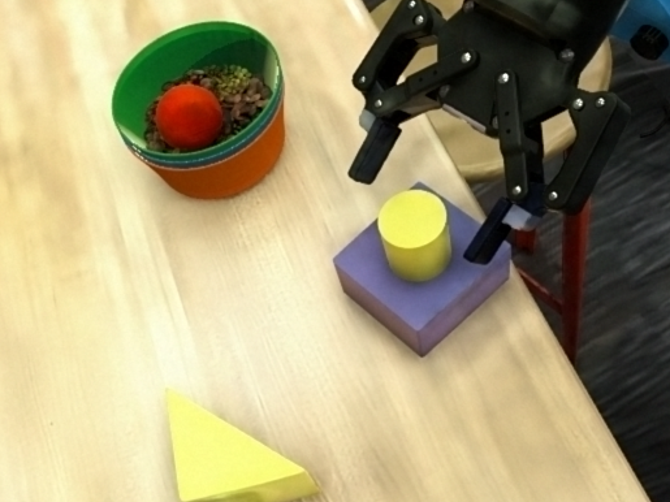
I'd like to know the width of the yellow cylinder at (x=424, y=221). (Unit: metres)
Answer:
0.037m
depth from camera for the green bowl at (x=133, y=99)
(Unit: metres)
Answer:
0.557m
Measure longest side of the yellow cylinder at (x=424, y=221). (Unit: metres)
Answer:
0.052m
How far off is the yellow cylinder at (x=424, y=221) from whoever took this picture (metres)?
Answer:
0.428m
